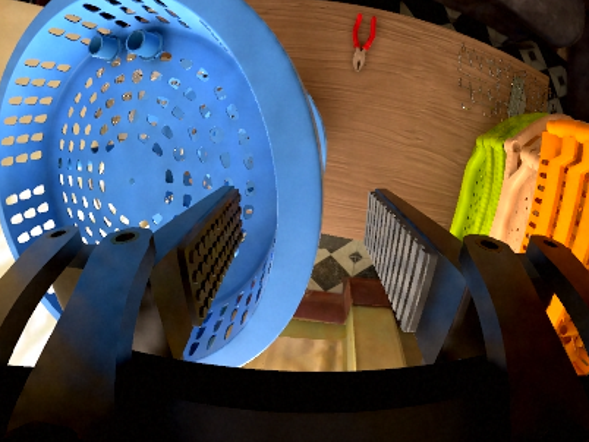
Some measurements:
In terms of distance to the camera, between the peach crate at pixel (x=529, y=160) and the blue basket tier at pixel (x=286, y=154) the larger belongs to the peach crate.
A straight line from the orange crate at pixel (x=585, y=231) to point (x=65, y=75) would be 54.7 cm long.
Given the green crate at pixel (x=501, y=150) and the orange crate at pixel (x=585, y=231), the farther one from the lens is the green crate.
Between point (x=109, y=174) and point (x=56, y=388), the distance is 22.5 cm.
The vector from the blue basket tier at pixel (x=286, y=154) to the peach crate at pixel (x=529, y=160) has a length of 46.6 cm.
